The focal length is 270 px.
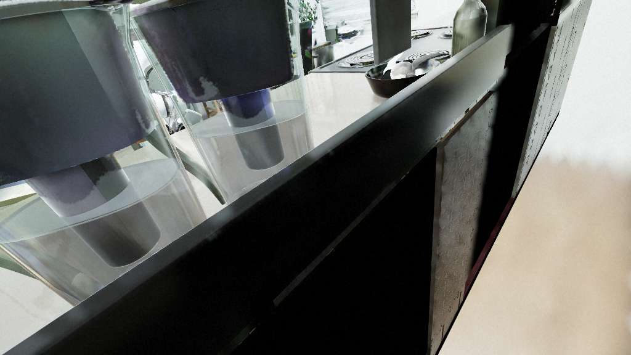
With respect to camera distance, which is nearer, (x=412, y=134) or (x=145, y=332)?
(x=145, y=332)

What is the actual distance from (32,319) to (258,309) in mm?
266

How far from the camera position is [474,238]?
1.07 m

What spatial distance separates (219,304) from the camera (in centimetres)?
21.6

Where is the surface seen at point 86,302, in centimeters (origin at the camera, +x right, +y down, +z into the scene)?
(-13.8, 7.6, 16.5)

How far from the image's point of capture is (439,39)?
3.721 feet

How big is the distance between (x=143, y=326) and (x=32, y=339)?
0.05 metres

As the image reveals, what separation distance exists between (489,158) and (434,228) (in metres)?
0.44

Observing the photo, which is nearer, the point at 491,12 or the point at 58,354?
the point at 58,354

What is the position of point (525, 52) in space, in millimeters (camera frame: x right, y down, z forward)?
(681, -404, 888)

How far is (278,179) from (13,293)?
38.8 cm

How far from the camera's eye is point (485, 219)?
1.13 meters

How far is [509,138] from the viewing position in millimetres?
1064

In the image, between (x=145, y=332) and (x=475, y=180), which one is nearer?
(x=145, y=332)

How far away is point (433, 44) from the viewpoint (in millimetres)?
1076

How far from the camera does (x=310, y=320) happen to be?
350 mm

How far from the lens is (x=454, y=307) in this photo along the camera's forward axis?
1.04 metres

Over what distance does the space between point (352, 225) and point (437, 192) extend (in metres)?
0.30

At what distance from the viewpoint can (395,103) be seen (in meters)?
0.34

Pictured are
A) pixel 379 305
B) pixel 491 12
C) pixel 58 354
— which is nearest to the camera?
pixel 58 354

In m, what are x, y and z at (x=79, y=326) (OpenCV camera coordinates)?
(-0.130, 0.082, 0.151)

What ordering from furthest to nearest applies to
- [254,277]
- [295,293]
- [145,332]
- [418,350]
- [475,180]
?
[418,350], [475,180], [295,293], [254,277], [145,332]

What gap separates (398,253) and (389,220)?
107 mm
